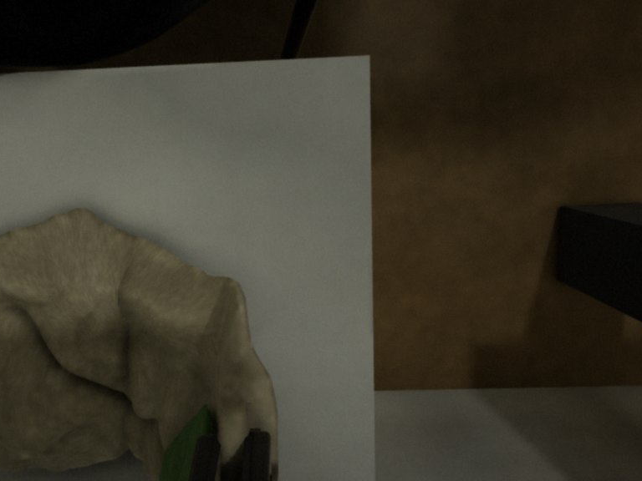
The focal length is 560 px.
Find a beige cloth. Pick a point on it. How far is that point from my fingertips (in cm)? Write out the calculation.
Where the fingertips would meet: pixel (234, 466), depth ≈ 16.0 cm
Beige cloth: pixel (44, 340), depth ≈ 24.5 cm
Ahead = object depth - fingertip depth = 24.5 - 16.0 = 8.5 cm
Right of the fingertips ≈ -8.8 cm
Down from the fingertips ≈ -2.1 cm
Distance = √(ahead² + right² + down²) = √(8.5² + (-8.8)² + (-2.1)²) = 12.4 cm
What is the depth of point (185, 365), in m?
0.213
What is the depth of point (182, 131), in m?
0.245
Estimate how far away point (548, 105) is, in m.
0.929
